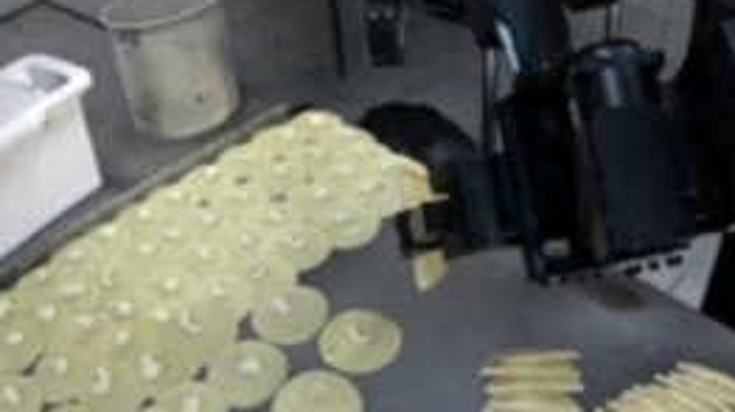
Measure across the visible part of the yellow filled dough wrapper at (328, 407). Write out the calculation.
Real span ≈ 8.9 cm
Opposite edges: (272, 407), (361, 407)
Span in pixels = 361 − 272 = 89 px
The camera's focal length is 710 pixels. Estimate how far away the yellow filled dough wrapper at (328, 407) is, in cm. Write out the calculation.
Distance from the camera = focal length × real span / span in pixels = 710 × 8.9 / 89 = 71.0 cm
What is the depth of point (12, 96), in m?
0.786
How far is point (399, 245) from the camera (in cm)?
45.8
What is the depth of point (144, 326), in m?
0.763
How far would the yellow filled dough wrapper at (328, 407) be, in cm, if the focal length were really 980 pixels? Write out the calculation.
Distance from the camera = focal length × real span / span in pixels = 980 × 8.9 / 89 = 98.0 cm
